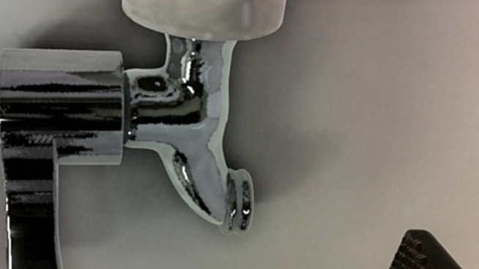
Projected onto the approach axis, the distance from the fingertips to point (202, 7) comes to 6 cm.
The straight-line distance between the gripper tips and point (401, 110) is 12 cm.
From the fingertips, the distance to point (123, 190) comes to 9 cm.
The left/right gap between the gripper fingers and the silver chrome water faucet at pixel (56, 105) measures 2 cm to the left.
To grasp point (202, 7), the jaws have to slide right.
